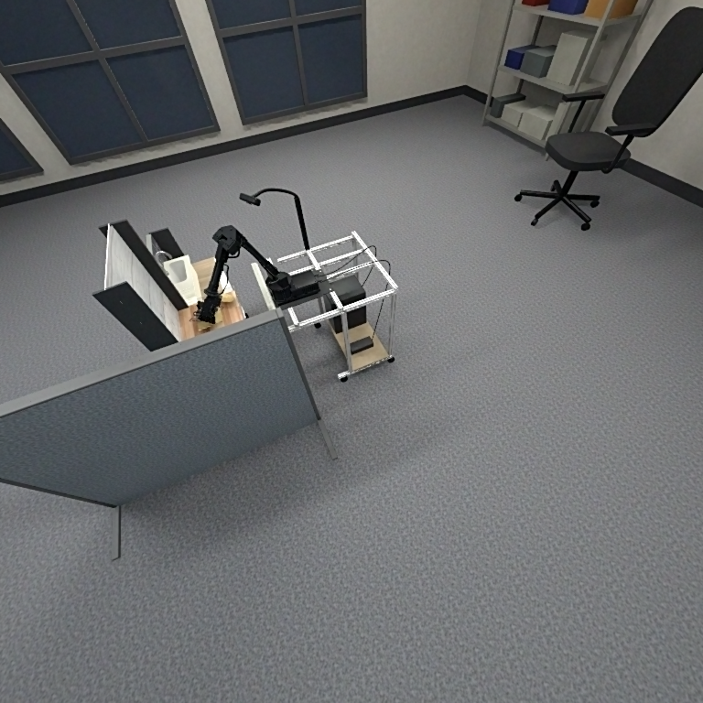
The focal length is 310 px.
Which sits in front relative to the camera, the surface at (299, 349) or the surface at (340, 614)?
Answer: The surface at (340, 614)
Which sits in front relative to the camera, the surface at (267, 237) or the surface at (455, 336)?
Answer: The surface at (455, 336)
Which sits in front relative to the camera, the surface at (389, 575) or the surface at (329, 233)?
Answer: The surface at (389, 575)
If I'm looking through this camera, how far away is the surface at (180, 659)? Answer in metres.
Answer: Approximately 1.14 metres
